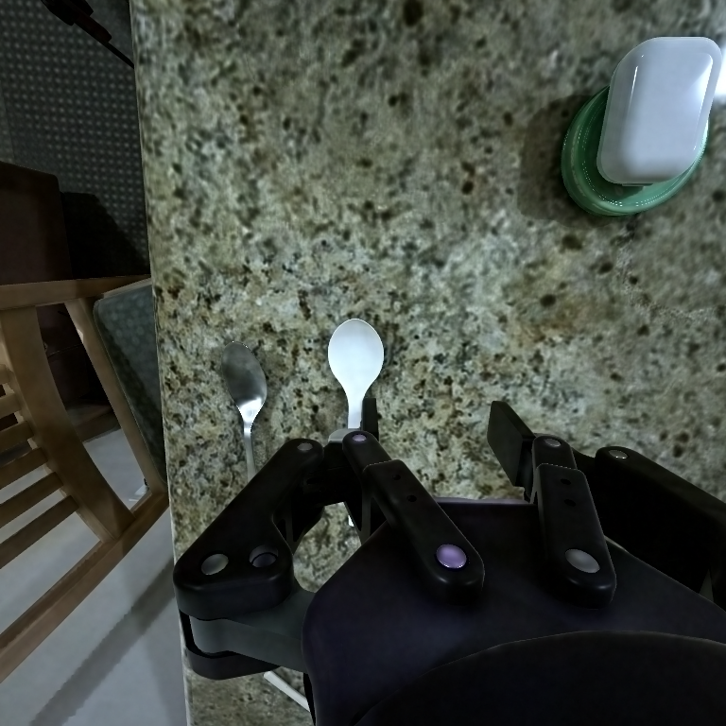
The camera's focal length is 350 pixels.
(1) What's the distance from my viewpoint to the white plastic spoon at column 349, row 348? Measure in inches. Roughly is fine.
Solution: 9 inches.
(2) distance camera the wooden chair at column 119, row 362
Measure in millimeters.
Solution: 613 millimeters.
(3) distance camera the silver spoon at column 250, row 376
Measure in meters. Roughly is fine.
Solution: 0.25 meters.
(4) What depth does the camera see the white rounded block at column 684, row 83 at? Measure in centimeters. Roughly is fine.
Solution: 16 centimeters.
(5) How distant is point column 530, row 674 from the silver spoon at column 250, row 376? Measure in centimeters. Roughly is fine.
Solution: 23 centimeters.
